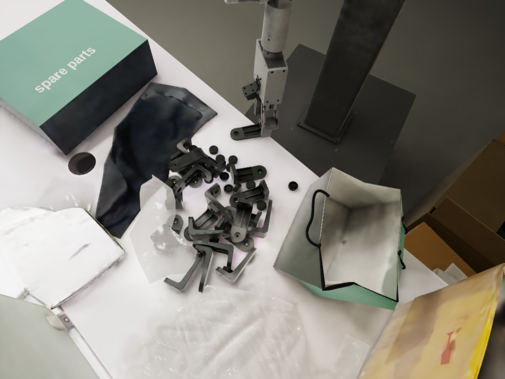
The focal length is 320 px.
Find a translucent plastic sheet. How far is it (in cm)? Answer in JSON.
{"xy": [152, 246], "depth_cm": 62.8}
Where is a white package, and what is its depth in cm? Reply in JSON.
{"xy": [33, 264], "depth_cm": 60.2}
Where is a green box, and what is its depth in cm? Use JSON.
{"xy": [87, 120], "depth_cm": 75.9}
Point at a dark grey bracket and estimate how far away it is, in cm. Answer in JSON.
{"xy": [210, 197], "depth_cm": 69.4}
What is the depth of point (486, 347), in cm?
34.2
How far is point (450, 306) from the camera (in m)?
0.46
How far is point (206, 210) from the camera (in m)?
0.71
